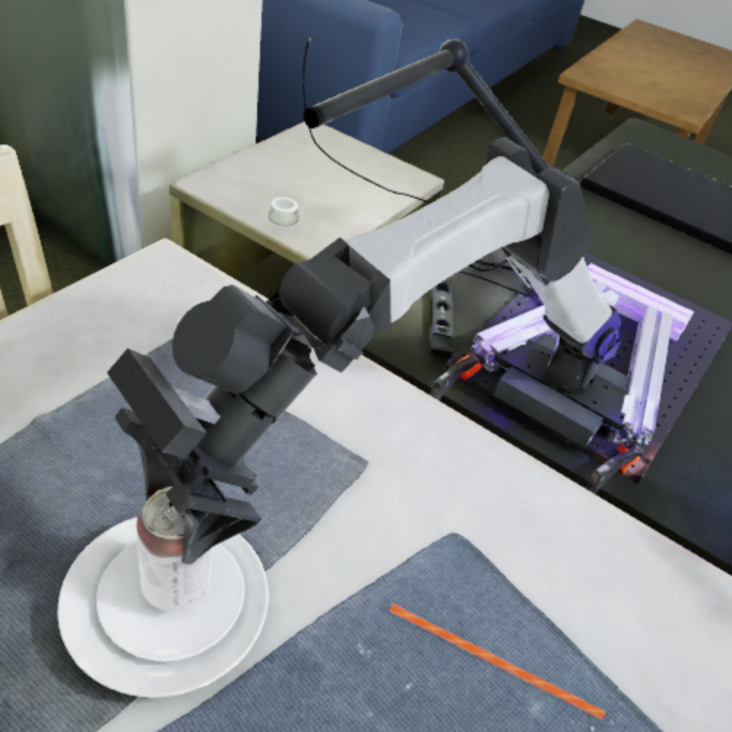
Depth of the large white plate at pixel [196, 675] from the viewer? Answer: 70 cm
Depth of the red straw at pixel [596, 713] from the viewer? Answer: 75 cm
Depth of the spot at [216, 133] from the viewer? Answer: 229 cm
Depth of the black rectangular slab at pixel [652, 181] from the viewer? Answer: 163 cm
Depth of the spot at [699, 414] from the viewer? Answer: 114 cm
